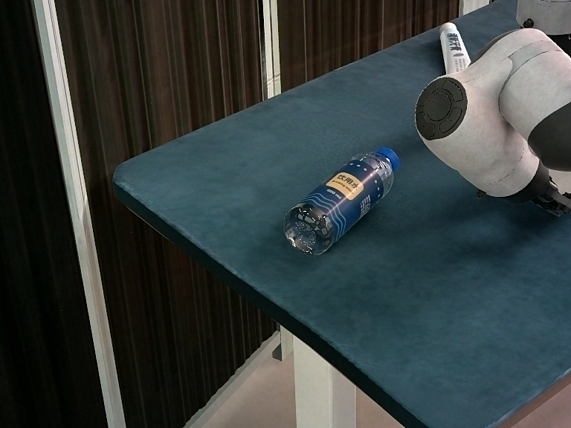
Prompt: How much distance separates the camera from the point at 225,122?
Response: 1.70 m.

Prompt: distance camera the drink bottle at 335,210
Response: 1.38 m.

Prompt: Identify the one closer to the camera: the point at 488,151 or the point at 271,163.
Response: The point at 488,151.

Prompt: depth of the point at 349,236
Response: 1.44 m.

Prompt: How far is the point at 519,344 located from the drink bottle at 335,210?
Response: 0.29 m.

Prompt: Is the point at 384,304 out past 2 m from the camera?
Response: No.

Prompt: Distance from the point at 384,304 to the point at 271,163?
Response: 0.36 m.

